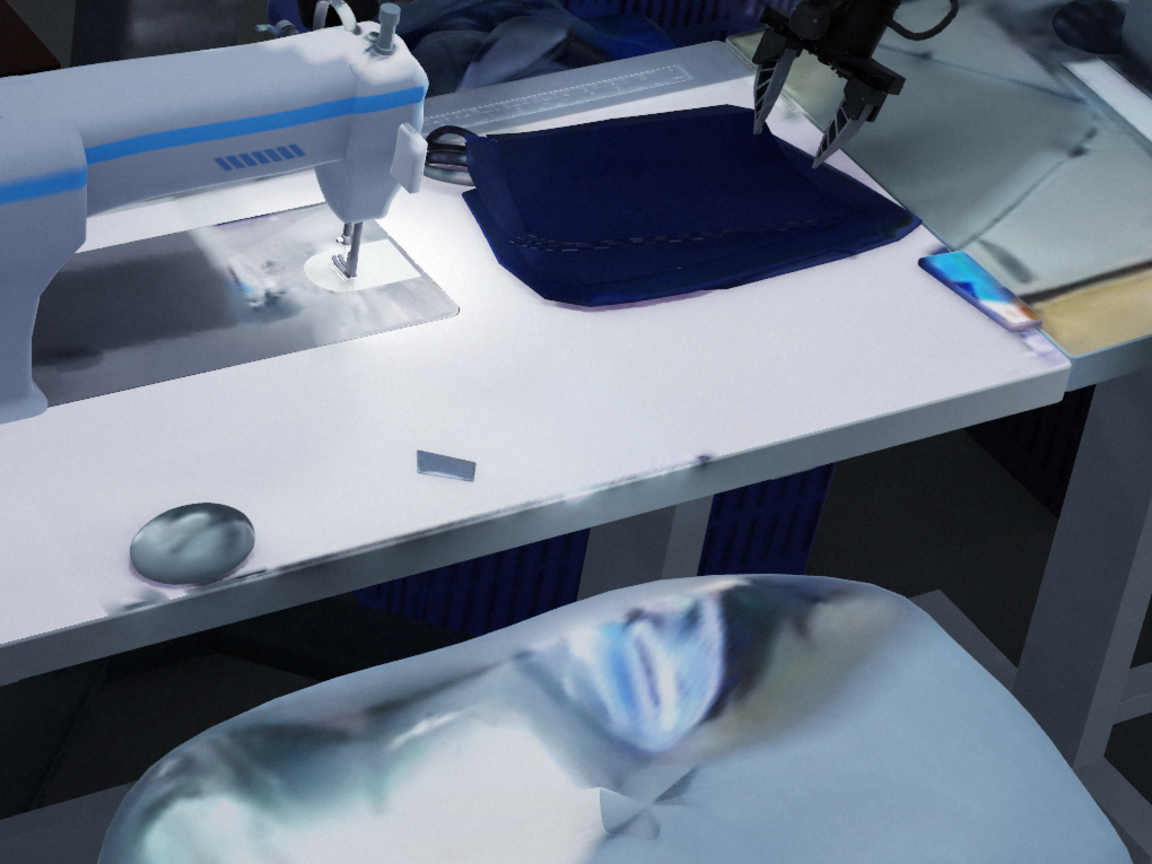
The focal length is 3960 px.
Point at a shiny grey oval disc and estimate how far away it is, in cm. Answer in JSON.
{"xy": [209, 544], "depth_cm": 291.6}
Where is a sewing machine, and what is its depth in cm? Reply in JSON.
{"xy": [37, 179], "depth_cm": 294.5}
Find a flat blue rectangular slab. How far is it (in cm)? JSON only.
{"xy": [1013, 308], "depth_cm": 338.7}
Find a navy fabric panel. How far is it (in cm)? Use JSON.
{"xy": [600, 203], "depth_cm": 337.5}
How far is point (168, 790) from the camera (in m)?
2.823
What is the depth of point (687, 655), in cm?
305.8
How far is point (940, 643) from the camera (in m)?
3.113
